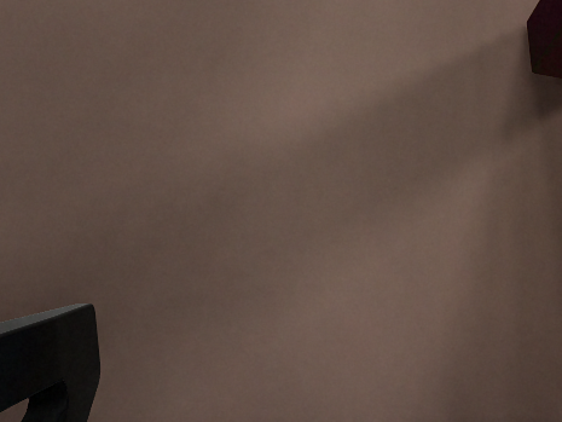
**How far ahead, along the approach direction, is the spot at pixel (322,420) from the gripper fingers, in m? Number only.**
0.080

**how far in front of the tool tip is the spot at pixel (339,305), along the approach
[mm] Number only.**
108

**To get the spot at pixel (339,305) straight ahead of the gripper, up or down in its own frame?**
down

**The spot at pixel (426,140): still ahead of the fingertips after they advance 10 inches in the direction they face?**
nope

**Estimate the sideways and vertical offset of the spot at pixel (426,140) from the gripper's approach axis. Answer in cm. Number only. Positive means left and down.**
[-3.1, 1.1]

